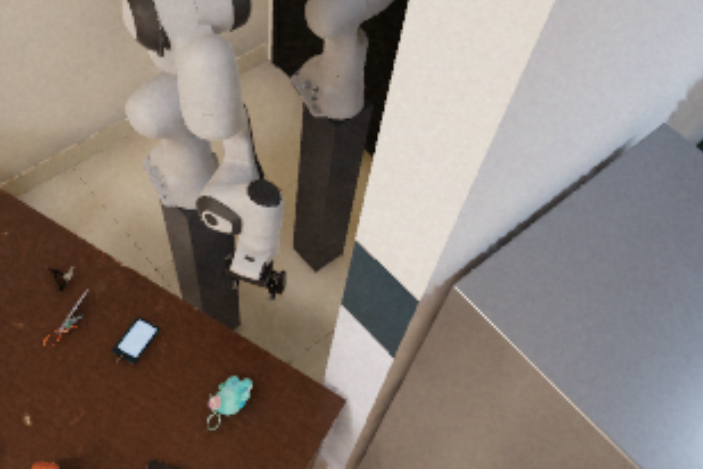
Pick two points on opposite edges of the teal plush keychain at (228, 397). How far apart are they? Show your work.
Actual span ≈ 11.1 cm
Edges: (211, 408), (252, 383)
Apparent span = √((252 - 211)² + (408 - 383)²) = 48 px
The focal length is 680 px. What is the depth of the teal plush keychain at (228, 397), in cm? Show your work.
Distance = focal length × actual span / apparent span = 680 × 11.1 / 48 = 157.2 cm
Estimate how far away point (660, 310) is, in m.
1.041
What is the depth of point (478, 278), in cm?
104.5
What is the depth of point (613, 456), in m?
0.957
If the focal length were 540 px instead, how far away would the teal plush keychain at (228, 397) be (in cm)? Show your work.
Distance = focal length × actual span / apparent span = 540 × 11.1 / 48 = 124.9 cm
